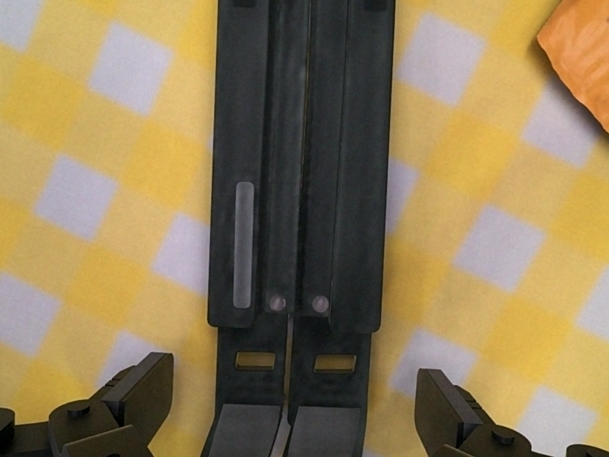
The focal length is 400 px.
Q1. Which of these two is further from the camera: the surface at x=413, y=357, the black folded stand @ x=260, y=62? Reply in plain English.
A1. Of the two, the surface at x=413, y=357 and the black folded stand @ x=260, y=62, the farther is the surface at x=413, y=357.

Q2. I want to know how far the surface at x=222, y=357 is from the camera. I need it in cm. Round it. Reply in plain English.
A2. Looking through the camera, the surface at x=222, y=357 is about 16 centimeters away.

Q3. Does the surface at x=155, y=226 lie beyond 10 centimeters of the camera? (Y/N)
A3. Y

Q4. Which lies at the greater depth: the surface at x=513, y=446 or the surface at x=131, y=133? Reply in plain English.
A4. As for the surface at x=513, y=446 and the surface at x=131, y=133, the farther away is the surface at x=131, y=133.

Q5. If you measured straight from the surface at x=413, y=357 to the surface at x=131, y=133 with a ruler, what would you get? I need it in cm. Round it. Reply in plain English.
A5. Measured point to point, the surface at x=413, y=357 and the surface at x=131, y=133 are 14 centimeters apart.

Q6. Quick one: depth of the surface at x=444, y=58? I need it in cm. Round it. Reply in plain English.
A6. The surface at x=444, y=58 has a depth from the camera of 15 centimeters.

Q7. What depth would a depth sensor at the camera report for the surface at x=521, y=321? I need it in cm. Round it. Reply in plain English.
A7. The camera depth at the surface at x=521, y=321 is 16 centimeters.

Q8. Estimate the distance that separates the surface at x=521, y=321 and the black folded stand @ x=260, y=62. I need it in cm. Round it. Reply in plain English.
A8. From the surface at x=521, y=321 to the black folded stand @ x=260, y=62 it is 14 centimeters.

